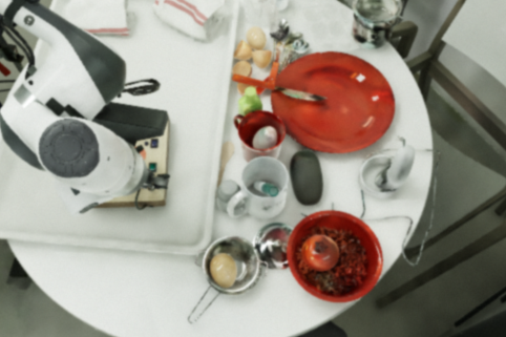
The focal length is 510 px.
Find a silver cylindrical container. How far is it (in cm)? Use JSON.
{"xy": [371, 12], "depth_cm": 114.6}
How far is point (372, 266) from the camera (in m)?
0.874
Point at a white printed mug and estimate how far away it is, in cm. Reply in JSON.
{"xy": [280, 180], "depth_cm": 95.3}
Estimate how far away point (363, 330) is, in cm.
154.7
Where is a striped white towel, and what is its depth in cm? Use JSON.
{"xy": [199, 9], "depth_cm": 113.8}
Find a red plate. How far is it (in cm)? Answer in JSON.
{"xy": [353, 120], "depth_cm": 105.3}
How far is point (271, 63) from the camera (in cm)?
114.3
